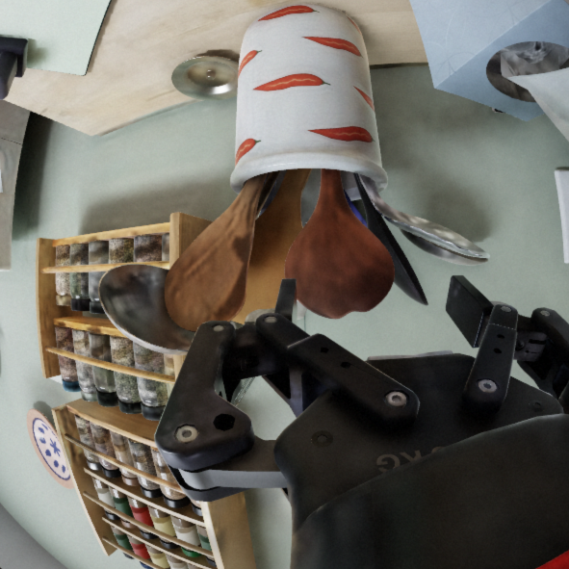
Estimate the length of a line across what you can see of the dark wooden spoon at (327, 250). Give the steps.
True size ≈ 6.2 cm
Opposite edges: (285, 275), (366, 227)
Size in the image = √((366 - 285)² + (275 - 227)²) = 94 px
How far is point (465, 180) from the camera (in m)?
0.319
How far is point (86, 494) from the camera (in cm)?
35.9
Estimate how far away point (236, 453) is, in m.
0.064
